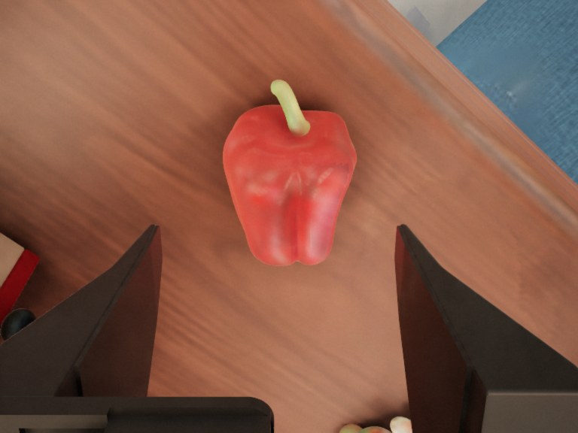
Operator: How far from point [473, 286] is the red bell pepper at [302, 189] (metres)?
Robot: Somewhere around 0.124 metres.
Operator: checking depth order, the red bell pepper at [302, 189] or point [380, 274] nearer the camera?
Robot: Going with the red bell pepper at [302, 189].
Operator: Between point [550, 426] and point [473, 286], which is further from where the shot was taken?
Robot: The farther one is point [473, 286].
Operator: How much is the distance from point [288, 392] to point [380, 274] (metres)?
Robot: About 0.089 metres apart.
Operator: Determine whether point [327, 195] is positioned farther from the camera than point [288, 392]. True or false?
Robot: False
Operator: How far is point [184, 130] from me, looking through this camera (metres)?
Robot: It's about 0.274 metres away.
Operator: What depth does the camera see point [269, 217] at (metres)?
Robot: Estimated at 0.241 metres.
